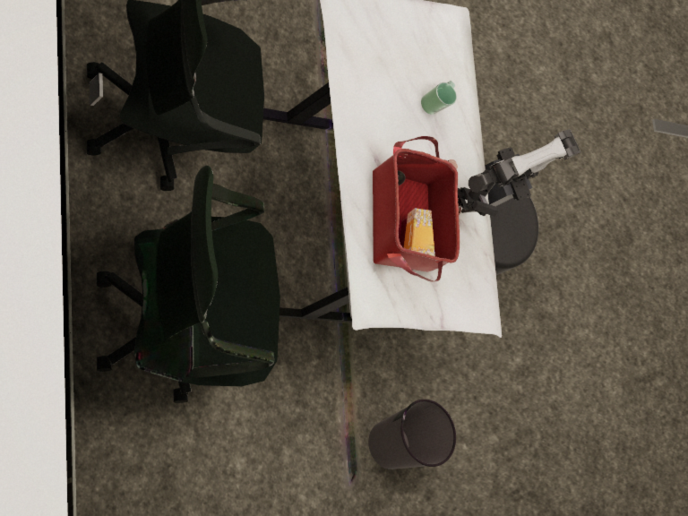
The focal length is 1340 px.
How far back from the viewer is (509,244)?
5.573 m

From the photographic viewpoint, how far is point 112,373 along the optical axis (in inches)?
183.93

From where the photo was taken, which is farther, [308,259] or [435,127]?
[308,259]

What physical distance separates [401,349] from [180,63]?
5.265 feet

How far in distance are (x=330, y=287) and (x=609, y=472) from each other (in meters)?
1.553

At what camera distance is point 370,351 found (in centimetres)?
529.9

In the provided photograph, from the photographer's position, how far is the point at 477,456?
544.3cm

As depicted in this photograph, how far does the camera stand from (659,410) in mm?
6084

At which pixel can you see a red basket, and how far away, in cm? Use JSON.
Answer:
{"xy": [426, 190], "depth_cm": 472.8}

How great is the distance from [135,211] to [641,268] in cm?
257.9

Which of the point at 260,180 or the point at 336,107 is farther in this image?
the point at 260,180

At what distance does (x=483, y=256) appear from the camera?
15.723ft

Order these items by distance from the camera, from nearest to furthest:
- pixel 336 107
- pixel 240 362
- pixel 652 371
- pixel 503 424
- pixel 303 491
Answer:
1. pixel 240 362
2. pixel 336 107
3. pixel 303 491
4. pixel 503 424
5. pixel 652 371

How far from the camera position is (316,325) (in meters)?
5.195

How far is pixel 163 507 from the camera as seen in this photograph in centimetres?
463.4

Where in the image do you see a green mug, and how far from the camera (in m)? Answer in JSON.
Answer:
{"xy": [447, 91], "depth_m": 4.816}

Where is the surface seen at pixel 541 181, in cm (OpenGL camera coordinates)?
(90.0, 34.9, -608.6)

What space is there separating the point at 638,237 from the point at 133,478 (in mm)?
2864

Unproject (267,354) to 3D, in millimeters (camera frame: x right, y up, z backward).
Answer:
(-245, -308, -4277)
